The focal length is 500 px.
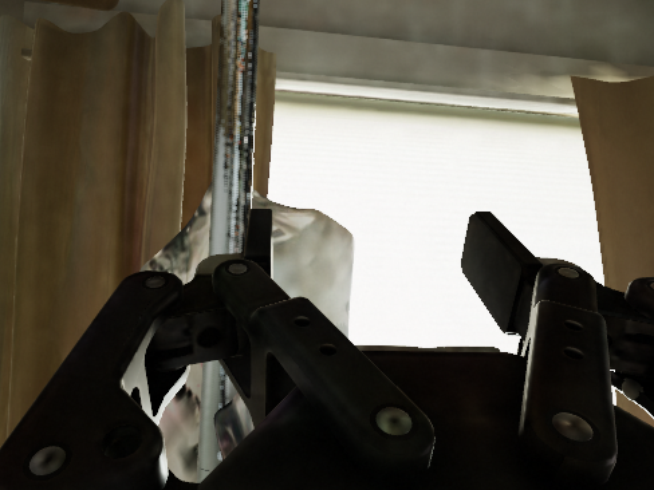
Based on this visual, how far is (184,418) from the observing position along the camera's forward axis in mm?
325

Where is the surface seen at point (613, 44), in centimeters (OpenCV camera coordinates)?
(87.9, -62.3, 163.3)

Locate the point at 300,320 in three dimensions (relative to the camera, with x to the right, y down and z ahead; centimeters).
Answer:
(-0.5, 1.4, 9.4)

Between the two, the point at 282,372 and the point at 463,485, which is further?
the point at 282,372

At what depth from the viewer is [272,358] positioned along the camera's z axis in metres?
0.10

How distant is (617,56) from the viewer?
1.63 meters

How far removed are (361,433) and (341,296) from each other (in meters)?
0.26

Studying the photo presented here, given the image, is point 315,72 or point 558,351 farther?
point 315,72

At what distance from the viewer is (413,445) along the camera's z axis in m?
0.07

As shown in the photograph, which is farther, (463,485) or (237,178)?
(237,178)

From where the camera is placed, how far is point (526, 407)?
0.267 feet

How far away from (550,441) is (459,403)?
1.6 cm

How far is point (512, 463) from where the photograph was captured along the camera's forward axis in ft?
0.25

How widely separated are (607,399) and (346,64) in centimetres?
135.2

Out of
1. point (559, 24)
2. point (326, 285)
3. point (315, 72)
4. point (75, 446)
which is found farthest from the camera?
point (559, 24)

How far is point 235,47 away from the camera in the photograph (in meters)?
0.30

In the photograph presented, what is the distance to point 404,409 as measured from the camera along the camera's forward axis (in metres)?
0.08

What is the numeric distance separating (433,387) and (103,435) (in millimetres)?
55

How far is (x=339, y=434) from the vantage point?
7.6cm

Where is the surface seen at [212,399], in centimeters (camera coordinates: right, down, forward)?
(-6.5, 8.6, 28.0)

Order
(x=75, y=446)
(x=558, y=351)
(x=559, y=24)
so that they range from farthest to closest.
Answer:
(x=559, y=24) > (x=558, y=351) > (x=75, y=446)

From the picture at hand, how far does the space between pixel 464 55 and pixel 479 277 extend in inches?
55.58
